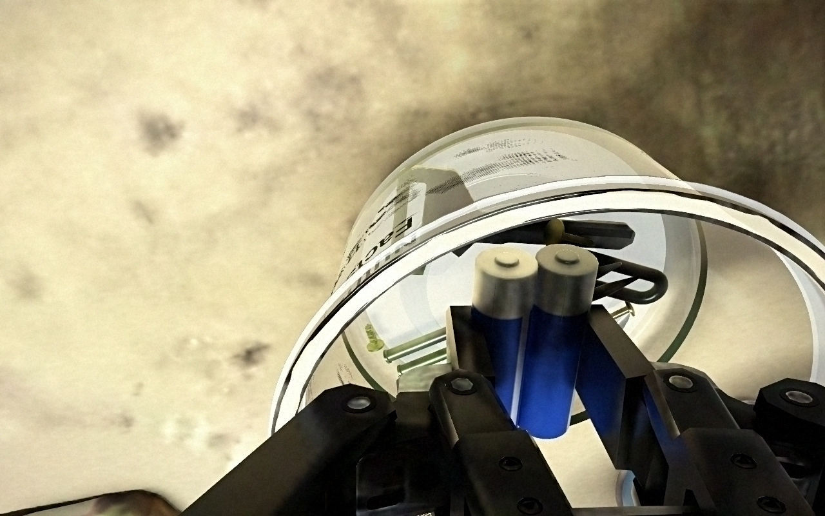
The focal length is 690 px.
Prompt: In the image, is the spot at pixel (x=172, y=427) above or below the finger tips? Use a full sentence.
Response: In the image, the spot at pixel (x=172, y=427) is below the finger tips.

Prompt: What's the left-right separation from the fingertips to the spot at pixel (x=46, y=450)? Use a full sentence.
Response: Centering the tool tip on the spot at pixel (x=46, y=450) calls for a sideways translation of 5.5 inches left.

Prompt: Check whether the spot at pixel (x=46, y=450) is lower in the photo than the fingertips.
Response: Yes.

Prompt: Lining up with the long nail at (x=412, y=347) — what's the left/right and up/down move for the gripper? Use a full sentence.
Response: Lining up the fingers on the long nail at (x=412, y=347) means moving them 1.0 inches left and 0.5 inches down.

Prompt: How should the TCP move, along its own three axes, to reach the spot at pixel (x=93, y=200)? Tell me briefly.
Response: Go 4.2 inches left, 1.3 inches up and 0.7 inches forward.

